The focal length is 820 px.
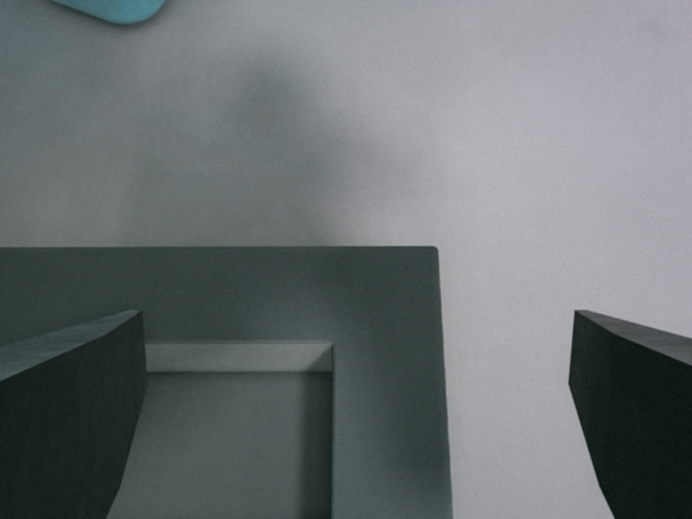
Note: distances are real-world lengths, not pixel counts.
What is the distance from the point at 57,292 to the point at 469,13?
189 millimetres

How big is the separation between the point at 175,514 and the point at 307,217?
0.12 metres

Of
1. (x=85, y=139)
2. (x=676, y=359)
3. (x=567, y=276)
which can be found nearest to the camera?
(x=676, y=359)

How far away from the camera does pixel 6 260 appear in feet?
0.50

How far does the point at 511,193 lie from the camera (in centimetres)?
25.0

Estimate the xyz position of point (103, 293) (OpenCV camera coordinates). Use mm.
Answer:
(-44, 6, 148)

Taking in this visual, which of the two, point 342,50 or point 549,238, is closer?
point 549,238

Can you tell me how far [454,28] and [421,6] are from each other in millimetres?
15

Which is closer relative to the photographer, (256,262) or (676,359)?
(676,359)

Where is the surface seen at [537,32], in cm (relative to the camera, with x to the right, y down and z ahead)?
(6.5, -7.8, 28.0)

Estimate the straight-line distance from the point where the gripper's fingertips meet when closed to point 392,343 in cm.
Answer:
4.0

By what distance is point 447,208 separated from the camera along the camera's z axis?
0.25 metres

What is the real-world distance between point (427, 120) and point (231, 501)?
154 mm

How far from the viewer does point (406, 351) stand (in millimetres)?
142

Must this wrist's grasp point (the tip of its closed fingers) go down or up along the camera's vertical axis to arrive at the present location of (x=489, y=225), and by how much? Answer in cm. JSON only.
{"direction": "up", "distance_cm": 2.3}

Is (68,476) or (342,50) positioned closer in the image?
(68,476)

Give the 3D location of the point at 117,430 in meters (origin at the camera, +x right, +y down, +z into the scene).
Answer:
(-0.025, 0.019, 0.090)

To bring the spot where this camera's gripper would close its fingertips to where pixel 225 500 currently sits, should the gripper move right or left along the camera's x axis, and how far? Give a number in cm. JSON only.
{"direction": "left", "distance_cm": 2.3}

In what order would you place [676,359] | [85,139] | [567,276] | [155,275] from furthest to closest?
[85,139] → [567,276] → [155,275] → [676,359]

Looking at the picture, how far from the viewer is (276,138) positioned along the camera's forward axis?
10.26 inches

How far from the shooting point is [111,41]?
0.28m

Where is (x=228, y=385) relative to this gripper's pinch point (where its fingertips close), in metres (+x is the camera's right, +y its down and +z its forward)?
(-0.024, 0.011, 0.052)

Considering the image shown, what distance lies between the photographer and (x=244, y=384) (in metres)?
0.15

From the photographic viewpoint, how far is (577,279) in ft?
0.78

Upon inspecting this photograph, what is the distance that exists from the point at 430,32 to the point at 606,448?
8.45 inches

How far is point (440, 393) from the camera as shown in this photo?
0.455ft
